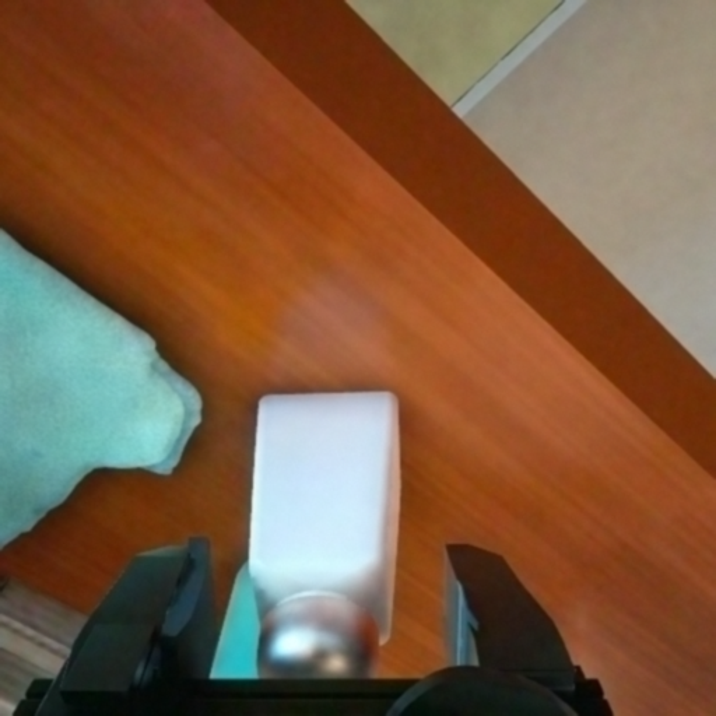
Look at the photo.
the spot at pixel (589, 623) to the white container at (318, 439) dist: 0.12 m
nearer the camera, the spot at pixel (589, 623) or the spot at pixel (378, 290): The spot at pixel (378, 290)
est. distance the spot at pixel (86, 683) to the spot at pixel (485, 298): 0.12 m
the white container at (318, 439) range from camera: 0.21 m
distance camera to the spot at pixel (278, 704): 0.14 m
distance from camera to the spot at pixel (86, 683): 0.13 m
